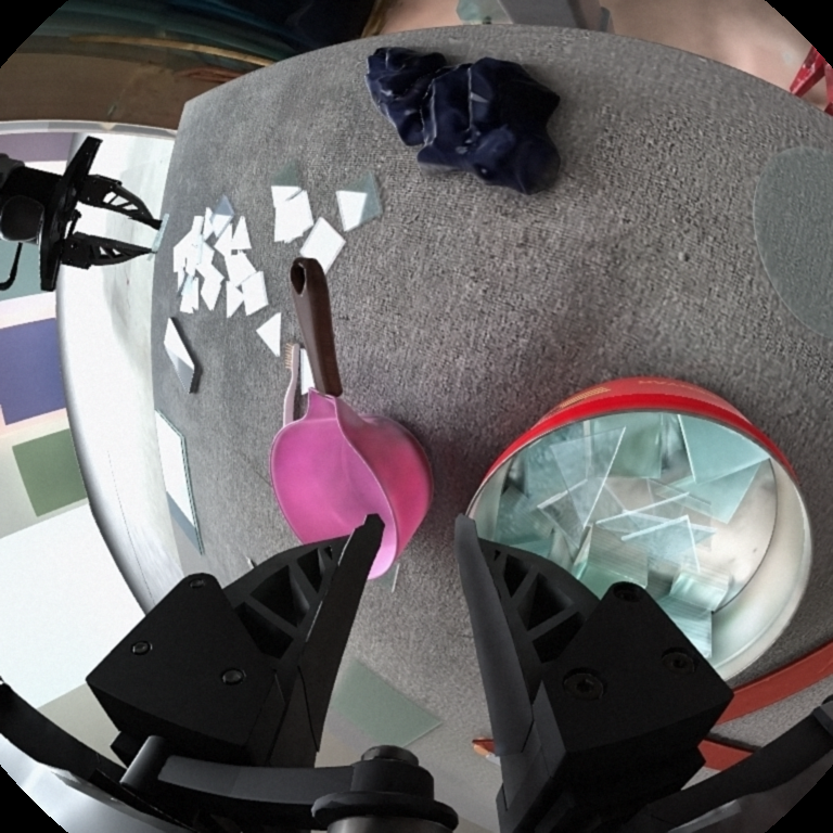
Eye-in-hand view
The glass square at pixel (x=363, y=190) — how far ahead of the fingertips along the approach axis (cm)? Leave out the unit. 24.8
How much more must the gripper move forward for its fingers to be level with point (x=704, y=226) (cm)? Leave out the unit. 9.6
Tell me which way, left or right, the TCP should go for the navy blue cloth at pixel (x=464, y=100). right
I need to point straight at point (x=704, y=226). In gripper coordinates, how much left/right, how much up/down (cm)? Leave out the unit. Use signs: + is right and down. 21.1, -16.1
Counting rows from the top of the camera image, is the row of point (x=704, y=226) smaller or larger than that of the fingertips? smaller
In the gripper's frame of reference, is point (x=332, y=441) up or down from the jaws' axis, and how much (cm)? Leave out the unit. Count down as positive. 4.2
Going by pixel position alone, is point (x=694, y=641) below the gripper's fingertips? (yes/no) yes
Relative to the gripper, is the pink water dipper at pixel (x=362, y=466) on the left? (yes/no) yes
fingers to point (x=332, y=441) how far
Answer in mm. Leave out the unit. 313
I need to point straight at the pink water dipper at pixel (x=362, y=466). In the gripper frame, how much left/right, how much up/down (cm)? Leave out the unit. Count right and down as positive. -5.9, 7.0
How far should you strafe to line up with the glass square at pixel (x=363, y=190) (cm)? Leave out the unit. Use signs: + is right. -5.1
